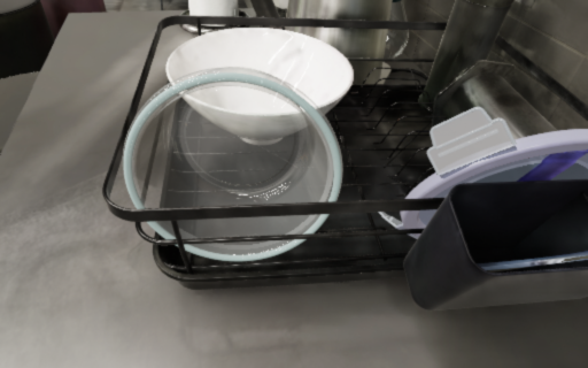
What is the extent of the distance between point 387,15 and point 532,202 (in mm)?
351

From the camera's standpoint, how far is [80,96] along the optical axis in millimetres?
538

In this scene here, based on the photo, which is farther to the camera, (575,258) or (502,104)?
(502,104)

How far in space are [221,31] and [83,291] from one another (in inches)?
11.51

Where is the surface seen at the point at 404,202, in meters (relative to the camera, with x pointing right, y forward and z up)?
(0.070, 0.245, -0.012)

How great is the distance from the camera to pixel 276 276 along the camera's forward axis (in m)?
0.290

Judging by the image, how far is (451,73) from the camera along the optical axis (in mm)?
438

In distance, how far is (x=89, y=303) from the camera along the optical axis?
12.33 inches

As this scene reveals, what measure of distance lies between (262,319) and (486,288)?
0.171 metres

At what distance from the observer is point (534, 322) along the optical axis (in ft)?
1.067

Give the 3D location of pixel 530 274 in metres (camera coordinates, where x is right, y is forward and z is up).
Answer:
(0.123, 0.201, -0.047)

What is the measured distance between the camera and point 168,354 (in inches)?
11.30

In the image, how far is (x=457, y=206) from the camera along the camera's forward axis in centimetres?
24.6

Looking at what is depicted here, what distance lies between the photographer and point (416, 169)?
0.444 m

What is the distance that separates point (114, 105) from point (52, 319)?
1.034ft

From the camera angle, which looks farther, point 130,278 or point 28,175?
point 28,175
